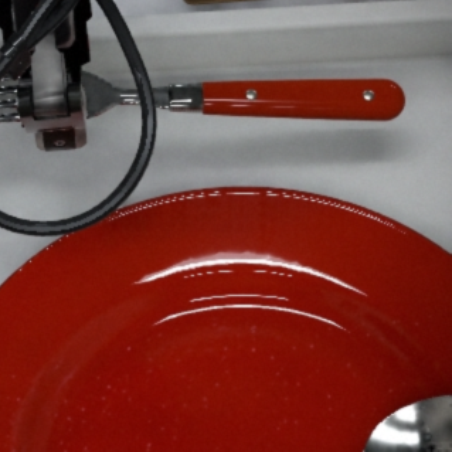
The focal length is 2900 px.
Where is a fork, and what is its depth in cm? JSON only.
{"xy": [380, 99], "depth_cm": 123.4}
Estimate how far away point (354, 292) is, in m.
1.225
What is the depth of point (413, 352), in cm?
121.2
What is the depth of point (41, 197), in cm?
127.5
